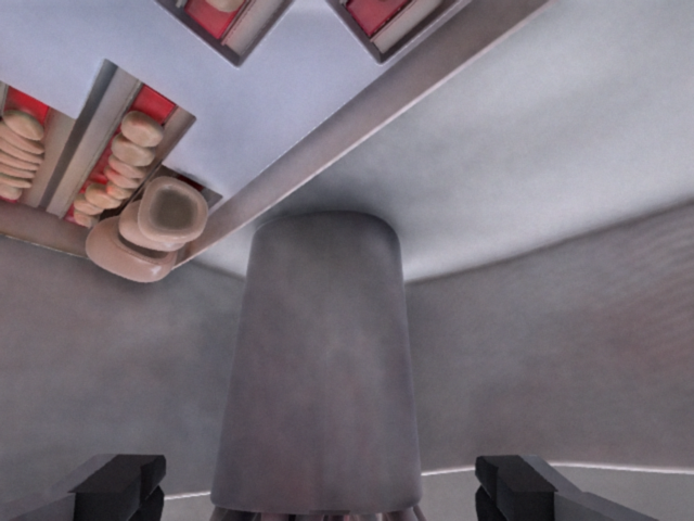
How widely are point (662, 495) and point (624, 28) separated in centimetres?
36.5

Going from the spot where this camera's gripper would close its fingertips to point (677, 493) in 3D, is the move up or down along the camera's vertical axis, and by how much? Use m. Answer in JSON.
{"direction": "down", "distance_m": 0.133}

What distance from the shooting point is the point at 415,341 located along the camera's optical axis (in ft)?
0.581

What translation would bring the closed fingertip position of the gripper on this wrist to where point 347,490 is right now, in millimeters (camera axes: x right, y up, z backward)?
(6, -4, -2)

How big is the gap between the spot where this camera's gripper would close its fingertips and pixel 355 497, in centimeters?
1.0

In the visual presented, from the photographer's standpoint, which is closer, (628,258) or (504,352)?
(628,258)

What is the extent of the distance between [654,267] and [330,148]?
0.133m

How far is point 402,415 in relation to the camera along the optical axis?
3.91 inches

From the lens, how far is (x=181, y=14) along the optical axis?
2.50 inches

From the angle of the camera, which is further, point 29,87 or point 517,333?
point 517,333

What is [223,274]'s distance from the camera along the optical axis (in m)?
0.175

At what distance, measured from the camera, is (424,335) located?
17.6 centimetres

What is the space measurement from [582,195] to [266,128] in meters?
0.116

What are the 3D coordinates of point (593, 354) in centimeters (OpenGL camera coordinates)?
(10.0, -3.8, -13.1)

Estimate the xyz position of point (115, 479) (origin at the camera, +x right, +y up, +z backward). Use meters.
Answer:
(-0.047, -0.044, -0.066)

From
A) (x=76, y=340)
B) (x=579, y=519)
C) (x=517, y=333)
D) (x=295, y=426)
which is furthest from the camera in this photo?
(x=517, y=333)

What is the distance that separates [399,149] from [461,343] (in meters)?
0.109

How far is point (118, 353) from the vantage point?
134mm

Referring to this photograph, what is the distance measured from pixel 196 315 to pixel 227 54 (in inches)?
4.92

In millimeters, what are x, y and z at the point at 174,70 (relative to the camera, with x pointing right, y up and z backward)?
(-38, 42, -71)

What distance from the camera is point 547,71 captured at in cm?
7.9

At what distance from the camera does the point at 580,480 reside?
0.273 m

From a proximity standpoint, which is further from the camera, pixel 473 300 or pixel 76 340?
pixel 473 300

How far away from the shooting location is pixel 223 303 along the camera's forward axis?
0.172 m

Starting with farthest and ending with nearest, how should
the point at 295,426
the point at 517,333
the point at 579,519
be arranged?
1. the point at 517,333
2. the point at 295,426
3. the point at 579,519

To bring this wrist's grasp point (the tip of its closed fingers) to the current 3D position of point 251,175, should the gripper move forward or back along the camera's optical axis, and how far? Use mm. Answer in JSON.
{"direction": "forward", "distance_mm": 19}

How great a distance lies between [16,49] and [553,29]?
11.4 centimetres
